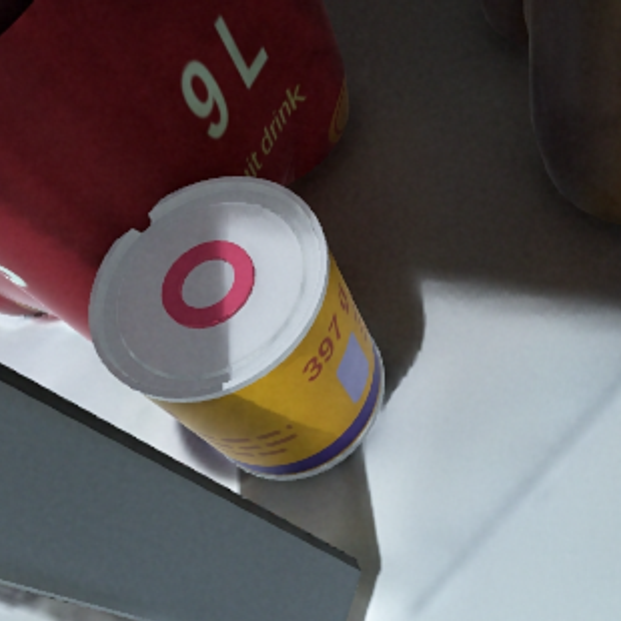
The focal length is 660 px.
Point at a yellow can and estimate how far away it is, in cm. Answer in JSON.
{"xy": [221, 293], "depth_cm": 19.7}
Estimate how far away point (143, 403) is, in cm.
28.6
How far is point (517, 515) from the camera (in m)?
0.225
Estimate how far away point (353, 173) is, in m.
0.315
